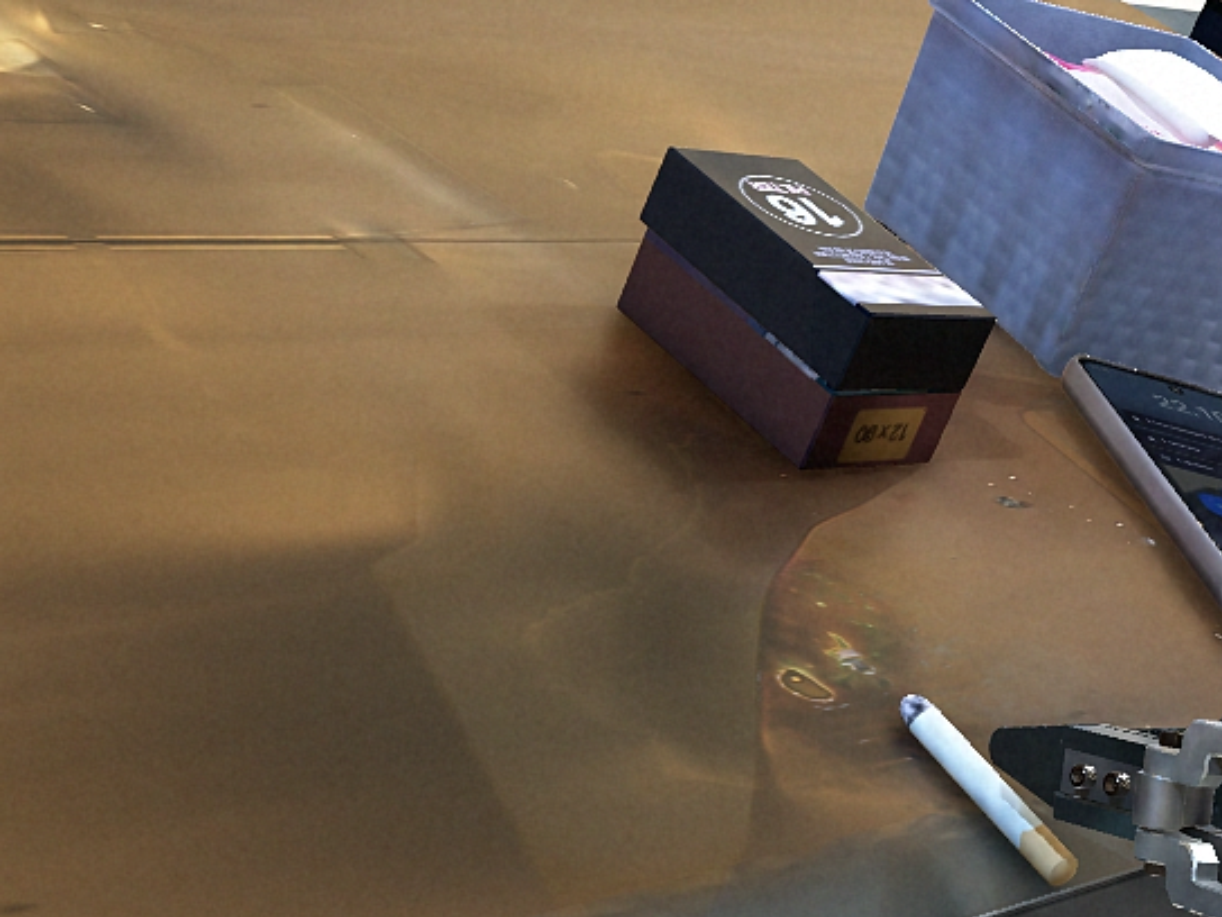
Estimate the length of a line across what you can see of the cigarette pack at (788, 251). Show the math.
True span ≈ 10.9 cm
Edges: (665, 153), (961, 389)
Span in the image = √((961 − 665)² + (389 − 153)²) = 379 px
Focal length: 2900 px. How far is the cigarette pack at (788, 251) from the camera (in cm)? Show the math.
Distance from the camera = focal length × true span ÷ span in the image = 2900 × 10.9 ÷ 379 = 83.4 cm
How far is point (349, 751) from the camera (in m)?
0.577
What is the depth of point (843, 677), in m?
0.692
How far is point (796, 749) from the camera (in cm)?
65.0
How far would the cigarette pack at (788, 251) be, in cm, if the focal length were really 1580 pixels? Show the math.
Distance from the camera = focal length × true span ÷ span in the image = 1580 × 10.9 ÷ 379 = 45.4 cm
